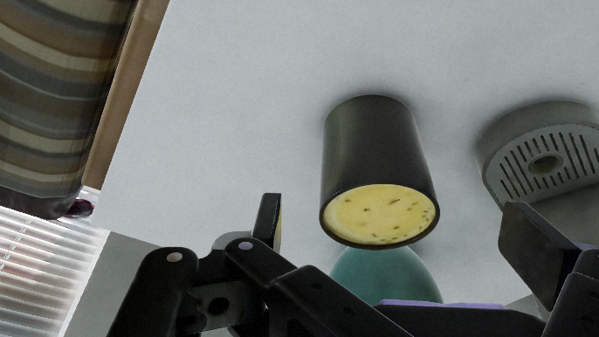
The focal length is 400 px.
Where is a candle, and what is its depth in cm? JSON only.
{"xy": [375, 155], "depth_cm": 28.8}
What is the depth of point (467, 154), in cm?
39.4
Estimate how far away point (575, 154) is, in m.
0.35
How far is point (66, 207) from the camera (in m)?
0.86
